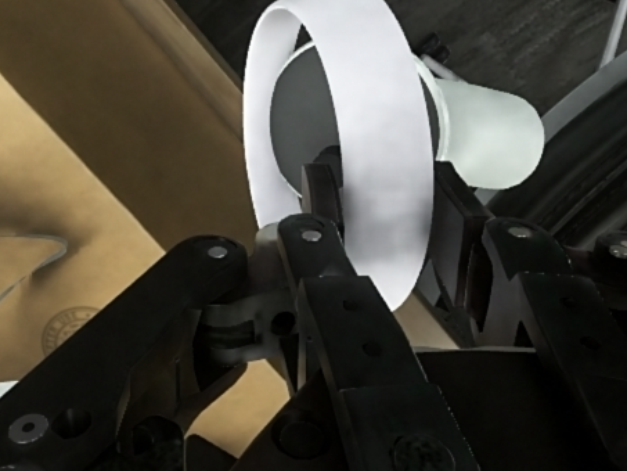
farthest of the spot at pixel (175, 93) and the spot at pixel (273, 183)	spot at pixel (175, 93)
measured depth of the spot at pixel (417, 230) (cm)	16
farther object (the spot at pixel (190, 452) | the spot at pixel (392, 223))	spot at pixel (190, 452)
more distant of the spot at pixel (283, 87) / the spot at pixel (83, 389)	spot at pixel (283, 87)
